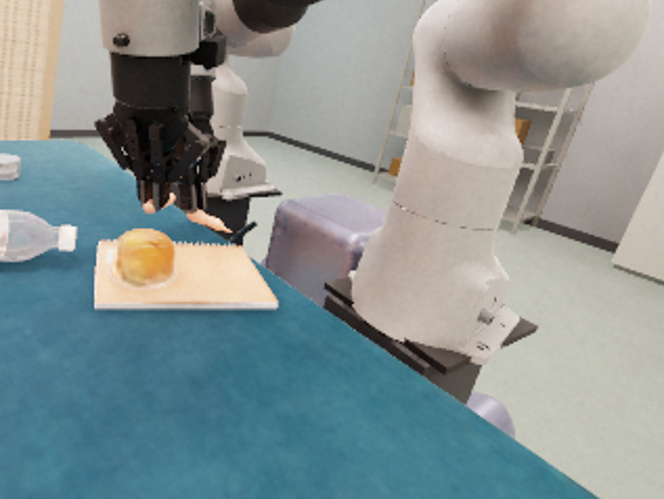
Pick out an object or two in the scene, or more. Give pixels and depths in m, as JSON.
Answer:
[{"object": "golden-brown dome", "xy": [137, 265], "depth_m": 0.436}, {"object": "tan spiral notebook", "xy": [229, 269], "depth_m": 0.548}]

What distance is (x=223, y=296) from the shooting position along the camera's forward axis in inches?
19.13

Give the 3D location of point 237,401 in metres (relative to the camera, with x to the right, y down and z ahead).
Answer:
(-0.088, 0.127, 0.367)

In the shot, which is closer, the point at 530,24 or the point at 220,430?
the point at 220,430

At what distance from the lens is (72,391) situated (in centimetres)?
31.0

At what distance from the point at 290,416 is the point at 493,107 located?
38.0 centimetres

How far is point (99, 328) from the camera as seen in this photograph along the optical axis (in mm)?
381

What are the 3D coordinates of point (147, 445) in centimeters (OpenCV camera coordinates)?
(-13.8, 14.2, 29.9)

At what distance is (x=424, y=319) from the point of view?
52.3 centimetres

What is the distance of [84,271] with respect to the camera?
453 mm

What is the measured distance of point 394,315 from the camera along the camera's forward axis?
0.53 metres

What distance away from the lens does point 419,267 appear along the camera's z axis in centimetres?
51.0

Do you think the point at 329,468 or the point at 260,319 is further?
the point at 260,319

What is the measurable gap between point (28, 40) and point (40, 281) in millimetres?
823

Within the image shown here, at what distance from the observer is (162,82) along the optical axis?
318 millimetres

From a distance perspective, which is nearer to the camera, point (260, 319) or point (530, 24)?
point (530, 24)

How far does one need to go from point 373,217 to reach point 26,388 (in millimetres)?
645

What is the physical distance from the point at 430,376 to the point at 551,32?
1.132ft
